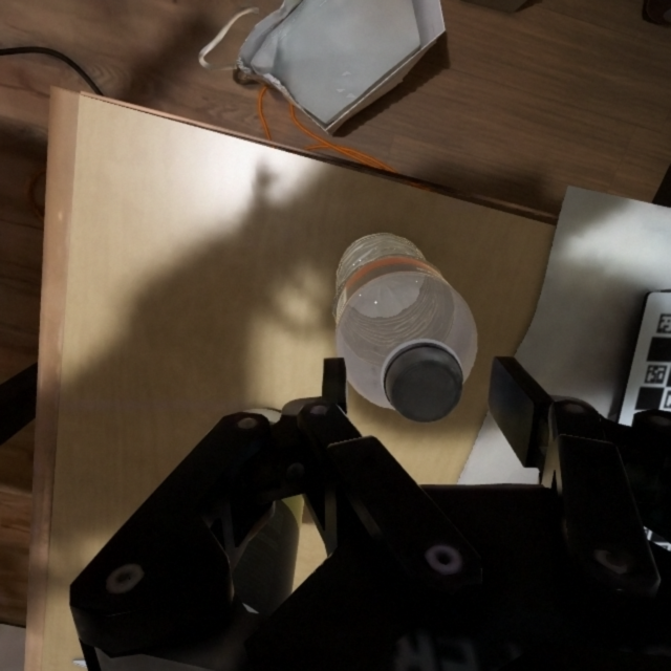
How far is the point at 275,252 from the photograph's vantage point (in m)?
0.348

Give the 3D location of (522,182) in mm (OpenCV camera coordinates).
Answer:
(431, -351, 1045)

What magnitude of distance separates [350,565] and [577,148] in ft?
3.868

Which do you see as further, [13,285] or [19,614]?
[19,614]

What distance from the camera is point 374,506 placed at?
3.10 inches

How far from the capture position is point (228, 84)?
988 millimetres

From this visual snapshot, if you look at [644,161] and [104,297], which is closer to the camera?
[104,297]

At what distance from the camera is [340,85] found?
0.809 metres

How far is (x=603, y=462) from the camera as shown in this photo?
9.0 centimetres

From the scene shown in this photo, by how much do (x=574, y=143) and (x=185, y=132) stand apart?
3.237ft

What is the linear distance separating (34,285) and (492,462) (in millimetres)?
1192

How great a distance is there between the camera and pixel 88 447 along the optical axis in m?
0.410

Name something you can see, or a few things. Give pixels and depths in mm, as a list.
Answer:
- clear soda bottle (370,285): 202 mm

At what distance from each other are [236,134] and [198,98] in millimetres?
810

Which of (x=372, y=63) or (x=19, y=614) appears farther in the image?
(x=19, y=614)

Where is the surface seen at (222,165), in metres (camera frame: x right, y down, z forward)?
(-0.081, -0.123, 0.328)

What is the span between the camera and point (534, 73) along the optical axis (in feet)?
3.188

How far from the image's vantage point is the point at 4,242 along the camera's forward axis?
3.648ft
